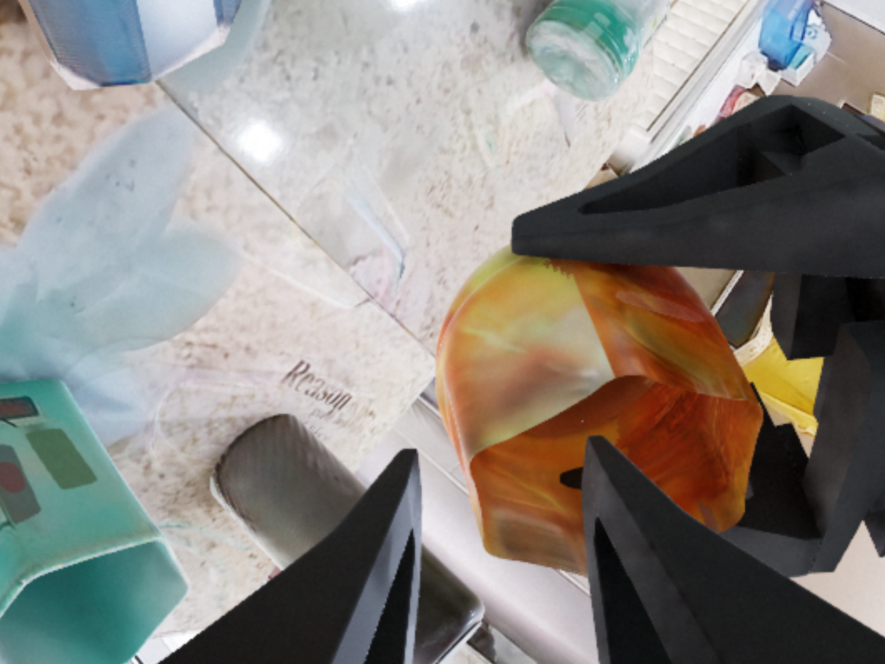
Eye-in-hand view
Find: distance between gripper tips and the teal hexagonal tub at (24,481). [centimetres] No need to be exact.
Approx. 18 cm
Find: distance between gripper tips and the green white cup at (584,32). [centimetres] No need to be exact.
Approx. 28 cm
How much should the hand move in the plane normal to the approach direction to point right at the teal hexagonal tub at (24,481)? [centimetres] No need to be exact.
Left 16 cm and down 6 cm
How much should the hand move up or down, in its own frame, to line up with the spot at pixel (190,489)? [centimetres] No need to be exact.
Down 19 cm
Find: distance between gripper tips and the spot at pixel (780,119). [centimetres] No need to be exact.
Approx. 10 cm
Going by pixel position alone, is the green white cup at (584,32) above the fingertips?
Yes
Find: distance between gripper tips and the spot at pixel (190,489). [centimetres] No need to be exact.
Approx. 31 cm
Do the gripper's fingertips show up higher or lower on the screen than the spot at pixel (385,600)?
Higher
